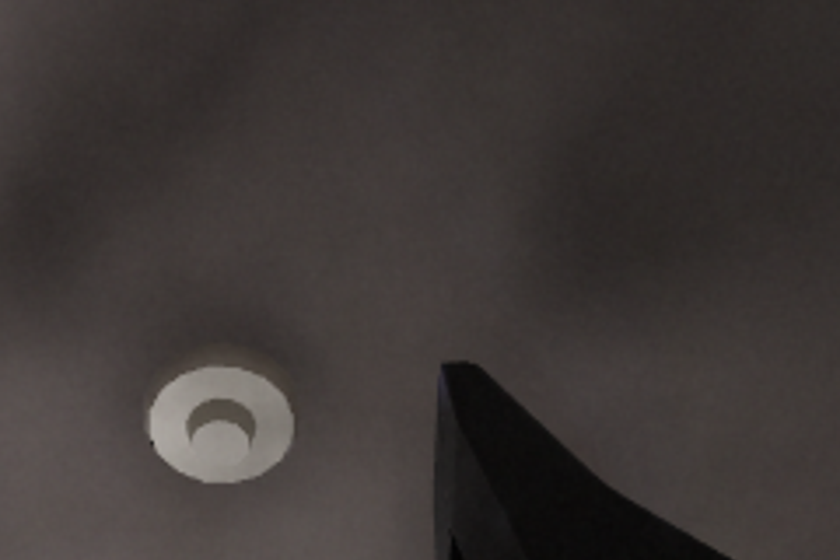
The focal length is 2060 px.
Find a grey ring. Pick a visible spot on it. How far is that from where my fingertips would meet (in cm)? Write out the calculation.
Where the fingertips would meet: pixel (167, 430), depth: about 16.4 cm
Grey ring: pixel (243, 428), depth: about 16.9 cm
Forward = object depth - fingertip depth = 16.9 - 16.4 = 0.5 cm
Right of the fingertips: about 0.6 cm
Down from the fingertips: about 0.0 cm
Straight-line distance = sqrt(forward^2 + right^2 + down^2) = sqrt(0.5^2 + 0.6^2 + 0.0^2) = 0.8 cm
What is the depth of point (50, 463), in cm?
18.1
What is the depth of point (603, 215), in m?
0.168
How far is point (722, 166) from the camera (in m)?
0.166
